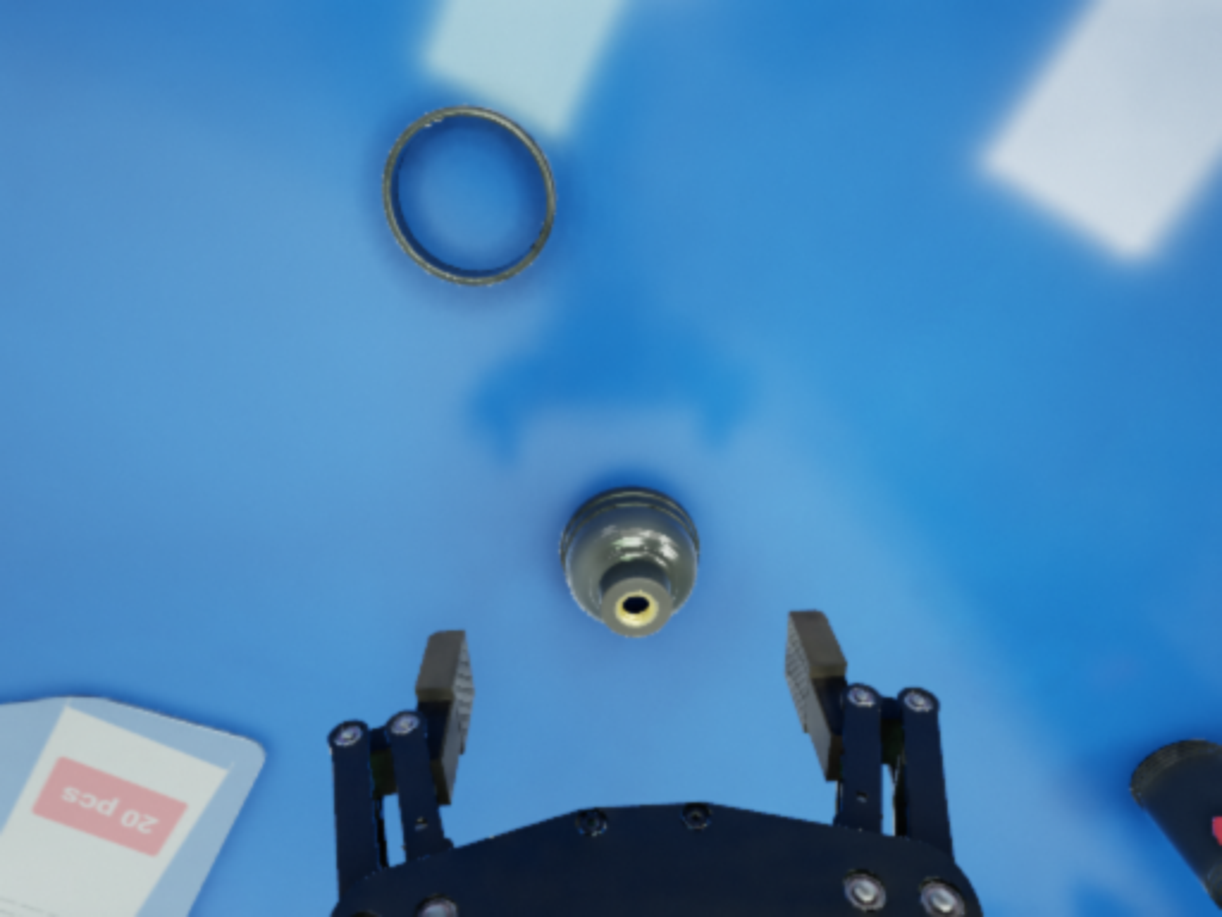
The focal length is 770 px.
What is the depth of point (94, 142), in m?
0.178
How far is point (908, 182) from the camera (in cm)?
18.9
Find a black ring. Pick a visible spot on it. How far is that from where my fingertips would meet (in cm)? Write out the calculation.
Where the fingertips would meet: at (629, 658), depth ≈ 17.1 cm
Black ring: at (495, 275), depth ≈ 18.6 cm
Ahead = object depth - fingertip depth = 18.6 - 17.1 = 1.5 cm
Right of the fingertips ≈ -3.2 cm
Down from the fingertips ≈ -8.9 cm
Total distance = √(ahead² + right² + down²) = √(1.5² + (-3.2)² + (-8.9)²) = 9.6 cm
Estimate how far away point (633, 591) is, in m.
0.200
